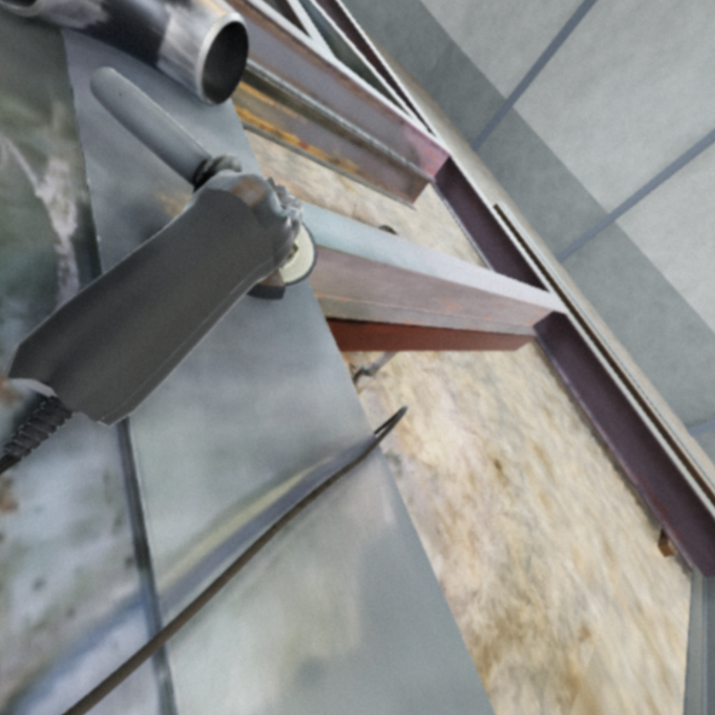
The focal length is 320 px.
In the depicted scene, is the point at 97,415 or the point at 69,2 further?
the point at 69,2

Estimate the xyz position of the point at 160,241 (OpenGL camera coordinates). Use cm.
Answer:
(-12.0, 6.9, -21.8)

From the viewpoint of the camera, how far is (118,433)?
217 millimetres

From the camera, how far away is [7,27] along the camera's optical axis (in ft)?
1.276

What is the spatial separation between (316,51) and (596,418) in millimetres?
1664

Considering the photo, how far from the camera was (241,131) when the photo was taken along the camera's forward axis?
20.75 inches

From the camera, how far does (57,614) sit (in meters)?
0.157

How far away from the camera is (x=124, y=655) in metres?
0.159

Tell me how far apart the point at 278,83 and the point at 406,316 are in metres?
0.965

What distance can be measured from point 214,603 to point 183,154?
0.324m

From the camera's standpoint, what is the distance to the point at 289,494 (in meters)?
0.239

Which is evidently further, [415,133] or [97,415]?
[415,133]

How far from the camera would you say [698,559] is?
97.5 centimetres

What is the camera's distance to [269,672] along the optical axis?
0.173m

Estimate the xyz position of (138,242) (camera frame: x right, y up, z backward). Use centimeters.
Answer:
(-18.6, 9.5, -30.3)

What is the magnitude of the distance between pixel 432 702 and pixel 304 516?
6.26 inches

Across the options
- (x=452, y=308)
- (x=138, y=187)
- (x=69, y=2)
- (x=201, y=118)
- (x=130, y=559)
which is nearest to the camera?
(x=130, y=559)
